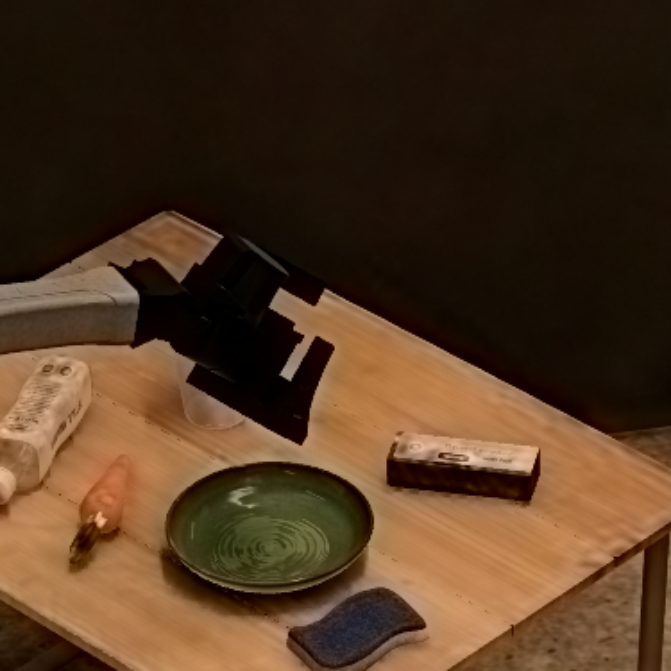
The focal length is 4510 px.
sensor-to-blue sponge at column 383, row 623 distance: 4.3 m
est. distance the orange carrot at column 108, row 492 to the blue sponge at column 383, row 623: 0.3 m
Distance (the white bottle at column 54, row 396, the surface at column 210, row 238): 0.4 m
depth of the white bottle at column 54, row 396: 4.6 m
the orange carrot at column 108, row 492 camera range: 4.4 m
